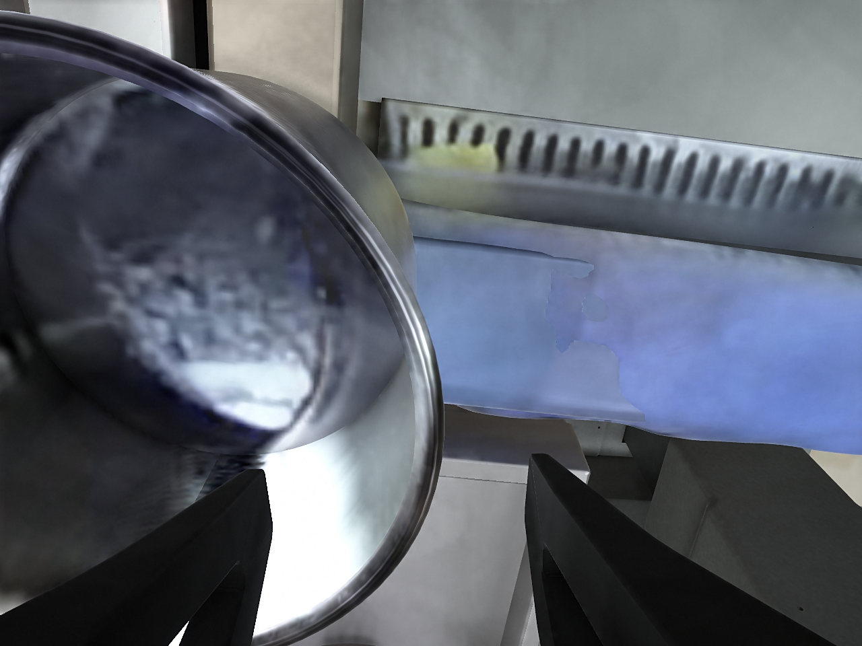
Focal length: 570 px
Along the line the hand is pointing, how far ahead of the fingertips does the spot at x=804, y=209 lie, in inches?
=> roughly 8.0 in
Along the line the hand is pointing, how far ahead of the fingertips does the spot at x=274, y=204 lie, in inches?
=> roughly 4.4 in
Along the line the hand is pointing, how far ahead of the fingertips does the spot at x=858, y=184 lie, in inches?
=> roughly 8.0 in
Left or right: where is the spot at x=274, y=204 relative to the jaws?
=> left
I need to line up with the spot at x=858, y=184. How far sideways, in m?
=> right 0.213 m
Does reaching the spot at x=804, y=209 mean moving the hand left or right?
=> right
